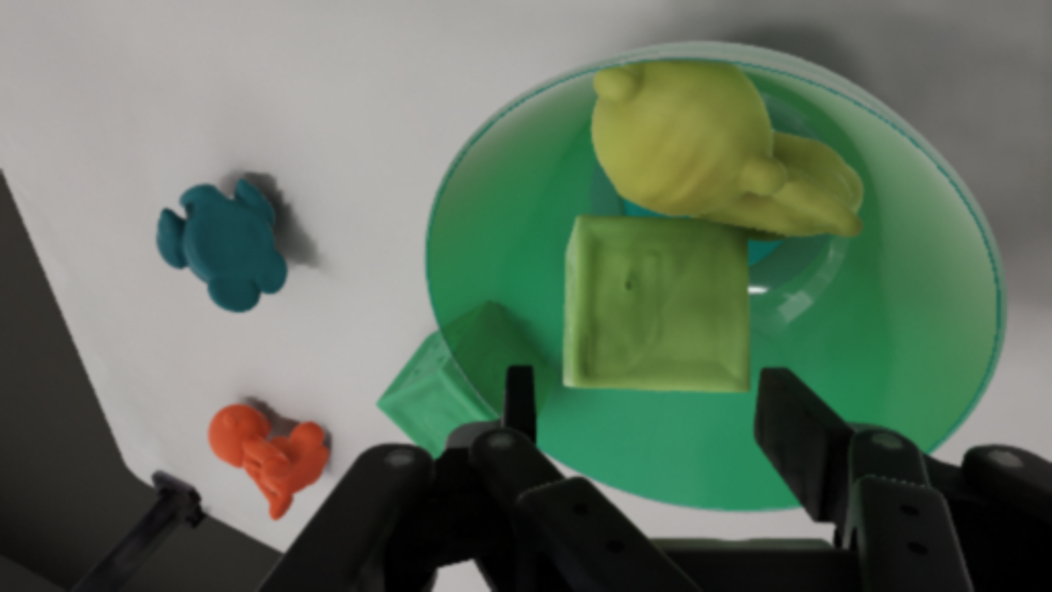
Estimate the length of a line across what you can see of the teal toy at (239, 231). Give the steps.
Physical size ≈ 4.9 cm
Endpoints: (195, 276), (269, 202)
Apparent size = √((269 - 195)² + (276 - 202)²) = 105 px
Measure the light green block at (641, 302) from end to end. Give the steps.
Physical size ≈ 5.8 cm
Endpoints: (565, 301), (749, 305)
Apparent size = √((749 - 565)² + (305 - 301)²) = 184 px
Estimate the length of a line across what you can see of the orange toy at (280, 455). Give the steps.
Physical size ≈ 7.6 cm
Endpoints: (236, 405), (308, 486)
Apparent size = √((308 - 236)² + (486 - 405)²) = 108 px
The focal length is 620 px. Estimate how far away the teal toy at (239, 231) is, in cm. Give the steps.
Distance = focal length × physical size / apparent size = 620 × 4.9 / 105 = 28.9 cm
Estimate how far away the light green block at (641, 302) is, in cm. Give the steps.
Distance = focal length × physical size / apparent size = 620 × 5.8 / 184 = 19.5 cm
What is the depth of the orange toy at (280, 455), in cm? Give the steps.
Distance = focal length × physical size / apparent size = 620 × 7.6 / 108 = 43.6 cm
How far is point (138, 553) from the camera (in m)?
0.535
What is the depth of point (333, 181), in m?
0.297
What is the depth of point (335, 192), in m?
0.300
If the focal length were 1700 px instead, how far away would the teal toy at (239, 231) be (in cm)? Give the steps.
Distance = focal length × physical size / apparent size = 1700 × 4.9 / 105 = 79.3 cm
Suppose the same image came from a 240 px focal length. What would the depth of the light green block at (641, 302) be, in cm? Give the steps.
Distance = focal length × physical size / apparent size = 240 × 5.8 / 184 = 7.6 cm
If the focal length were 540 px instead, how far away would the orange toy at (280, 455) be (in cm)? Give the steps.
Distance = focal length × physical size / apparent size = 540 × 7.6 / 108 = 38.0 cm
